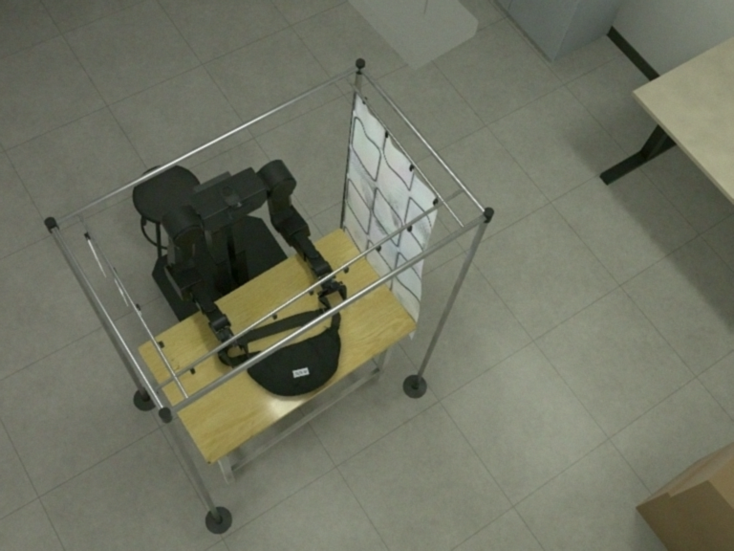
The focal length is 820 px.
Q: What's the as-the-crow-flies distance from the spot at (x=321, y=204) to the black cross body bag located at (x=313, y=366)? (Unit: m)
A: 1.42
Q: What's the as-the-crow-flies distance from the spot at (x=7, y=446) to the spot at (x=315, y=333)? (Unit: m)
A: 1.60
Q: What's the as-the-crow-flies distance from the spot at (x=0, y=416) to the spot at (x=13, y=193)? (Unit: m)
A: 1.21
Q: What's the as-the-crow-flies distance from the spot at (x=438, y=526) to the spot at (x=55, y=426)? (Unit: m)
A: 1.83
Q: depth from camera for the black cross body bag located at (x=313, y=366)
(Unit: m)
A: 3.24
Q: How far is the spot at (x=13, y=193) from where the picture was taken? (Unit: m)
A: 4.32
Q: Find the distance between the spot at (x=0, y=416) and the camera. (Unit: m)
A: 3.81
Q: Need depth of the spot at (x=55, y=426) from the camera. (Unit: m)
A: 3.81
